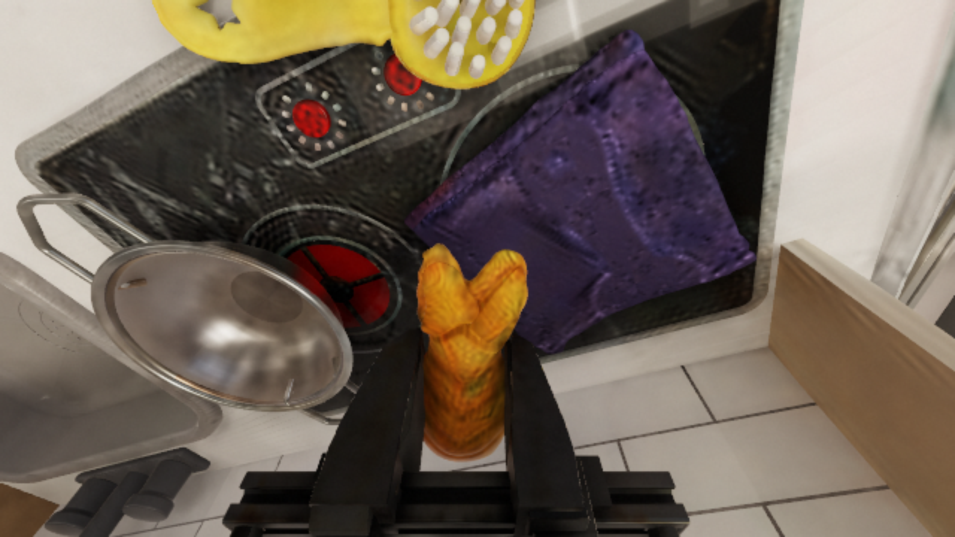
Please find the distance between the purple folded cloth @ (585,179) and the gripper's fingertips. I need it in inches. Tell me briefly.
Roughly 3.0 inches.
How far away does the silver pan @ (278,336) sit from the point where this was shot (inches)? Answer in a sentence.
That's 7.2 inches.
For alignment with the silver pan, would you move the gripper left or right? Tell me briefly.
Left, I think.
